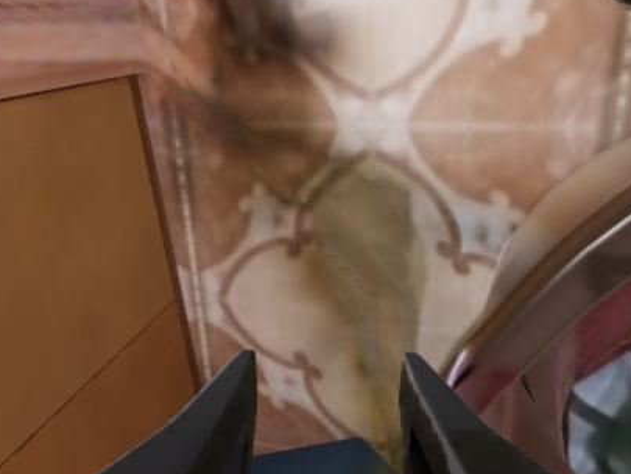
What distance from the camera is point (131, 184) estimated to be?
2.604ft

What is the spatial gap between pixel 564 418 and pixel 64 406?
0.58 meters

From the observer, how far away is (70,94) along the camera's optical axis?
673 mm

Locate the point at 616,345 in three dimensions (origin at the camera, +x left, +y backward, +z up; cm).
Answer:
(-32.6, -59.9, -11.6)

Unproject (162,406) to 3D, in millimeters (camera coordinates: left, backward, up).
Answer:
(243, -880, -267)

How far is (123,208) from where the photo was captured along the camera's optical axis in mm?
777

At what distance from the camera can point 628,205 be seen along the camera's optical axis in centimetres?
30.5

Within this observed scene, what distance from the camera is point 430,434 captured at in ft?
0.28

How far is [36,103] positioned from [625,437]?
714mm

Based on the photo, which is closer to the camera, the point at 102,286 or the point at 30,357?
the point at 30,357

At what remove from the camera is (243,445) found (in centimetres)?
10.4

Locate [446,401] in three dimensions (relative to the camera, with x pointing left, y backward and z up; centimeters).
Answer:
(-2.1, -8.9, -2.6)

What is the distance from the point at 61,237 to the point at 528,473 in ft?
2.24

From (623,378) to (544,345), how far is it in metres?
0.24

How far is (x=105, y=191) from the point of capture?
0.74m

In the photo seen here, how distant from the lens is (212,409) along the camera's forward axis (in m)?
0.09

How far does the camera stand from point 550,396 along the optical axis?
69.6 centimetres

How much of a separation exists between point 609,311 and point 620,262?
0.33 metres

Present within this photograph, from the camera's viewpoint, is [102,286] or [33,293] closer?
[33,293]

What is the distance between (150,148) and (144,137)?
0.88 inches
